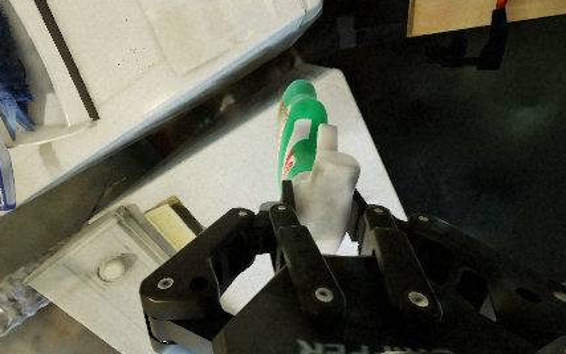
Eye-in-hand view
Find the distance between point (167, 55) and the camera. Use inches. Roughly 13.1 in
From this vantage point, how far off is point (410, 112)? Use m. Roughly 1.409 m
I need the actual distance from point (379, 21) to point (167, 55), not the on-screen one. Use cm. Roughly 122.2 cm
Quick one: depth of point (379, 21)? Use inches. Roughly 48.8 in
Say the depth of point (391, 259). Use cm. Roughly 8.5 cm
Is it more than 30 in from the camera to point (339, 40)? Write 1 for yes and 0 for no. 1
